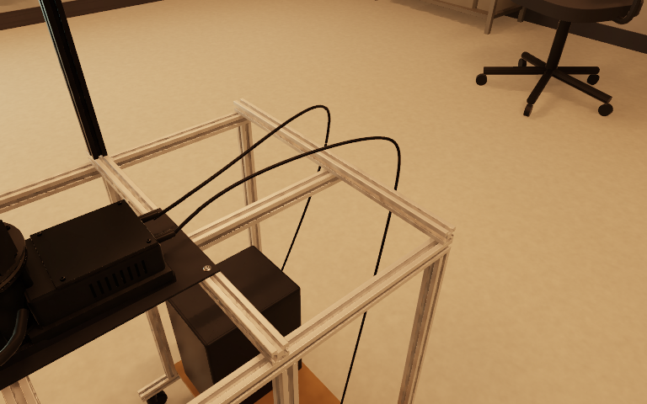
how far away is the surface at (302,374) from the camera in this shot
(a) 1.06 m
(b) 0.27 m
(c) 0.68 m
(d) 0.43 m
(a)
Is the distance from the camera to the surface at (379,335) greater than the distance to the surface at (51,182)?
(a) No
(b) Yes
(b)
Distance of the surface at (552,286) from camera < 3 m?
(a) Yes
(b) No
(a)
If I'm looking through this camera, how far away is the surface at (429,249)?
(a) 0.08 m
(b) 0.15 m
(c) 0.59 m
(d) 0.30 m
(c)
How far is the surface at (193,197) from where the picture was taken?
(a) 1.71 m
(b) 0.87 m
(a)
distance from camera to the surface at (549,244)?
(a) 0.78 m
(b) 1.54 m
(c) 0.20 m
(d) 0.40 m
(b)
